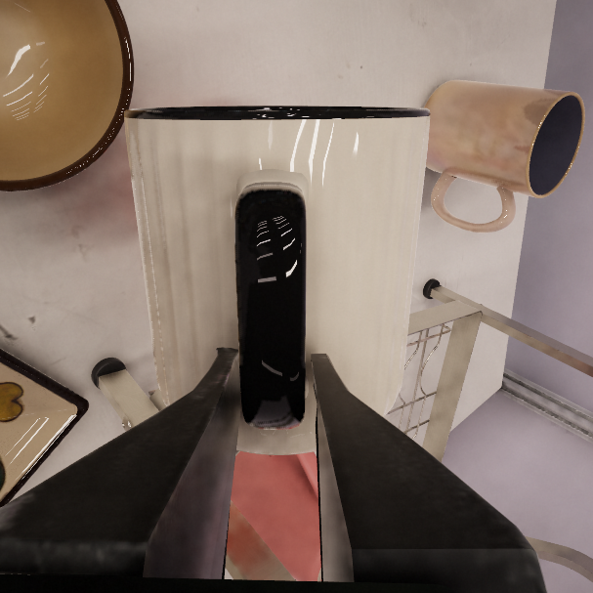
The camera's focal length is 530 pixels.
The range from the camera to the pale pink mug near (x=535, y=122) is 41.1 centimeters.
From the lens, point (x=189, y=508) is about 8.1 centimeters away.
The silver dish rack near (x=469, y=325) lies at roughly 56.9 centimeters from the camera.
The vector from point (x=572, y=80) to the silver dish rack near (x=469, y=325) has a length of 35.1 centimeters.
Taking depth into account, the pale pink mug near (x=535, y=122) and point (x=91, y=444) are 42.1 centimeters apart.
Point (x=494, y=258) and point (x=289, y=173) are 63.2 centimeters apart.
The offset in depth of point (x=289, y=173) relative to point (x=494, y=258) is -57.4 centimeters.
